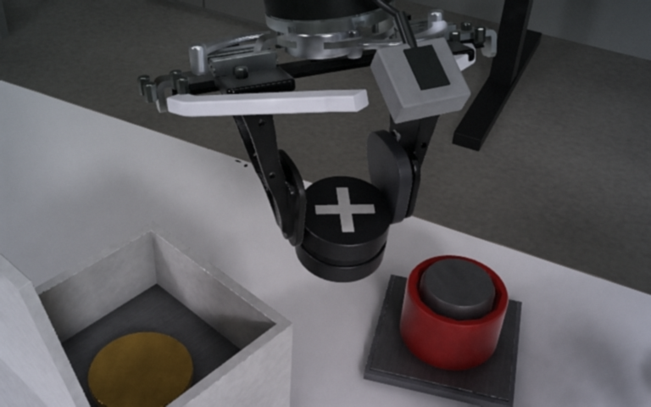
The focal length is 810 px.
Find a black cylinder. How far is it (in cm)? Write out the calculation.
Position in the image: (342, 242)
Edges: (334, 282), (353, 177)
Size in pixels = sqrt((353 - 334)**2 + (282 - 177)**2) = 107 px
Real size ~ 5.5 cm
Distance = focal length * real size / size in pixels = 810 * 5.5 / 107 = 41.6 cm
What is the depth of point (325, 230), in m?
0.399
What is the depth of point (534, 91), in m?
2.234
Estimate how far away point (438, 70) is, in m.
0.301
